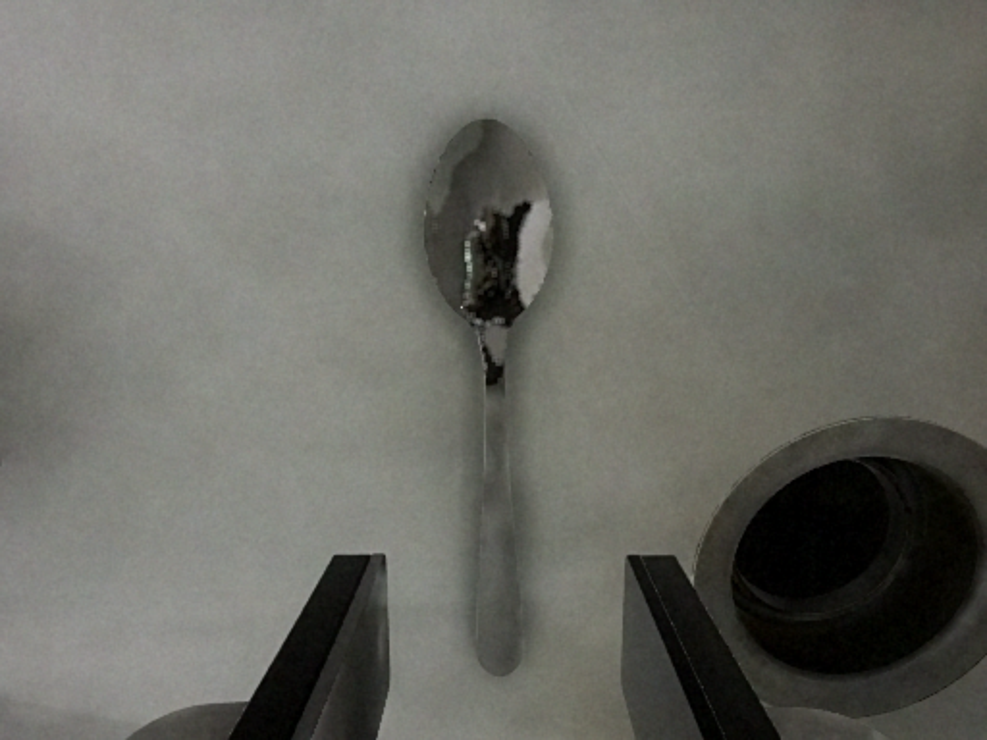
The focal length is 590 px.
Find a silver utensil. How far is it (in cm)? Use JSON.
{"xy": [506, 234], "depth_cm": 16.8}
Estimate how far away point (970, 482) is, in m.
0.20
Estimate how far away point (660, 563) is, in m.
0.08
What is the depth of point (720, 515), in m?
0.20
